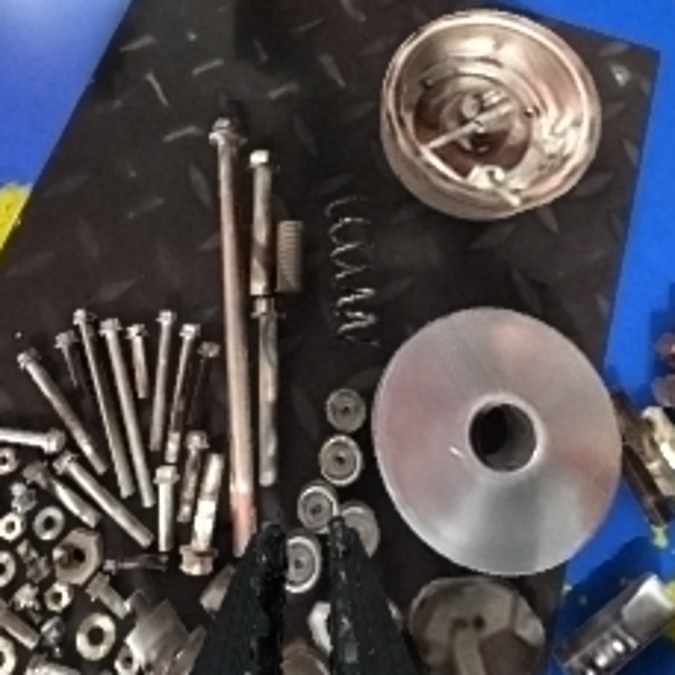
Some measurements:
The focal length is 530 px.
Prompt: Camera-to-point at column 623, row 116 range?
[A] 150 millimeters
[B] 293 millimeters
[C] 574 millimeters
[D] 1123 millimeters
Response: B

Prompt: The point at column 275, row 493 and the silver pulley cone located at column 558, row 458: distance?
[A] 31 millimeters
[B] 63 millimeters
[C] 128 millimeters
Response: C

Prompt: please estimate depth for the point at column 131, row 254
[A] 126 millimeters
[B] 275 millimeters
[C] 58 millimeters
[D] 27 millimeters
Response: B

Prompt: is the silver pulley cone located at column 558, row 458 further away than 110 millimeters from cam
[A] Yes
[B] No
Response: A

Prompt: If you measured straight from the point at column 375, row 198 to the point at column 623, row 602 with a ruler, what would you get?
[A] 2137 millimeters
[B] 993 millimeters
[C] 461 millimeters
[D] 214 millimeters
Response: D

